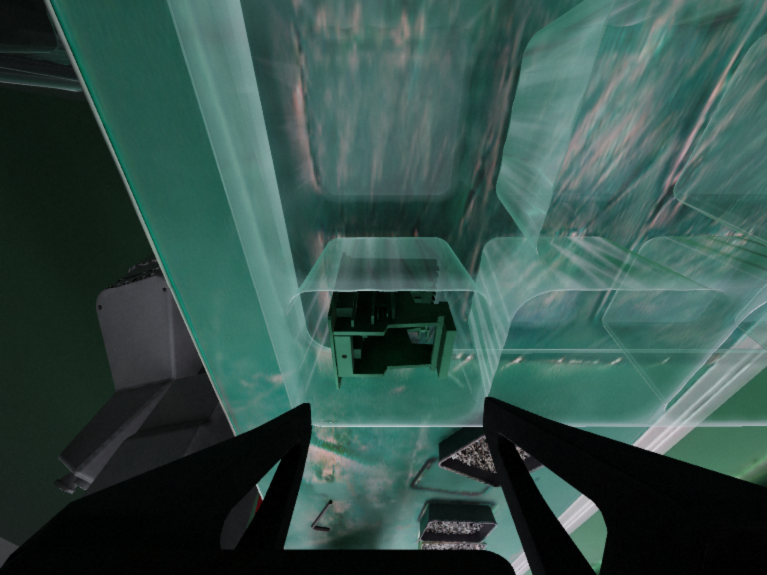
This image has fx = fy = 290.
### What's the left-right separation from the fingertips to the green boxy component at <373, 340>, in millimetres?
11 mm left

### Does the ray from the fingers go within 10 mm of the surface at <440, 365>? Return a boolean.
False

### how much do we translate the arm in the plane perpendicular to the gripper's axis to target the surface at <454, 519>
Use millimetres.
83 mm right / 280 mm down

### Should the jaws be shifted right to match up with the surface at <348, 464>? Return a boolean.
False

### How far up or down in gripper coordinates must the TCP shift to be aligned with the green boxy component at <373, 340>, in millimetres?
12 mm up

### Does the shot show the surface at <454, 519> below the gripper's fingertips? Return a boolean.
True

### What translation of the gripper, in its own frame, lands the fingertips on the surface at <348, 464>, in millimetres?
45 mm left / 182 mm down / 168 mm forward

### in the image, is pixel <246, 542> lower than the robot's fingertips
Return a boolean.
True

